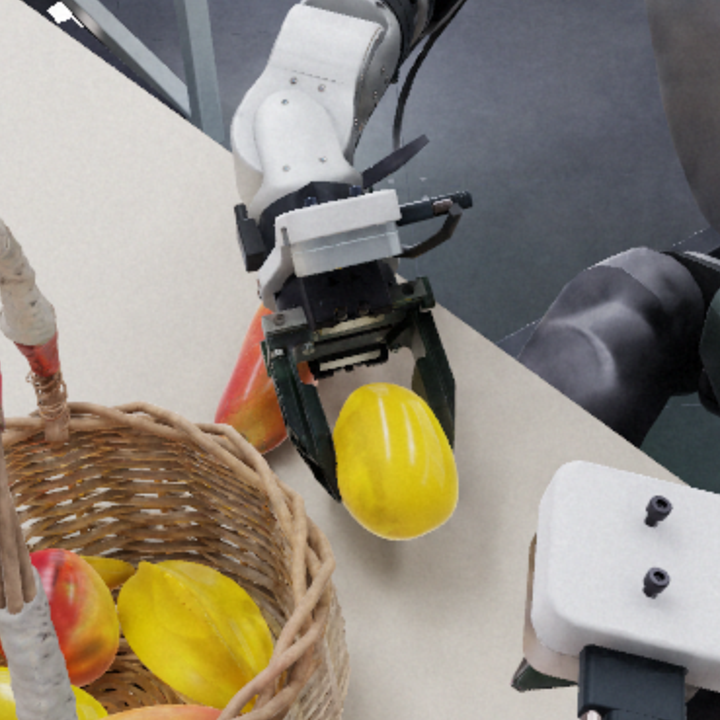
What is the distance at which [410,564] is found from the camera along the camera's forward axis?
0.63m

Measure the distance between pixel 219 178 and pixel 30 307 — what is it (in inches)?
14.93

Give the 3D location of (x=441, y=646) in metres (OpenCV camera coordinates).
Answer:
(0.036, 0.126, 0.598)

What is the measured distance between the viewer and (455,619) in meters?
0.61

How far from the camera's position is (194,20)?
210.7 centimetres

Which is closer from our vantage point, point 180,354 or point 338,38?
point 338,38

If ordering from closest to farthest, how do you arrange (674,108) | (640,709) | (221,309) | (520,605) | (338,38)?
(640,709) < (520,605) < (338,38) < (674,108) < (221,309)

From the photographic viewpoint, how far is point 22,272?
478 millimetres

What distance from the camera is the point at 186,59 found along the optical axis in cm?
216.5

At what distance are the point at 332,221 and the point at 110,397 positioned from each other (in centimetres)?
21.6

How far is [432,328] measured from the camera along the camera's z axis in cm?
62.8

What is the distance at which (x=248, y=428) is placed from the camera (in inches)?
26.36

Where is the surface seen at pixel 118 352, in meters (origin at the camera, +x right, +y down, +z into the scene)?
(-0.132, -0.004, 0.748)

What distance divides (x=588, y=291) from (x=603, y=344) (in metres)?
0.04

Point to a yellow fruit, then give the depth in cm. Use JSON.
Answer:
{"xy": [375, 451], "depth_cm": 58.0}

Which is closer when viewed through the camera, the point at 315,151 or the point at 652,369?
the point at 315,151

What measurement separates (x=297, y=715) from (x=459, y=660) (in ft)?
0.42

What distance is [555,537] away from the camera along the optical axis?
0.31 m
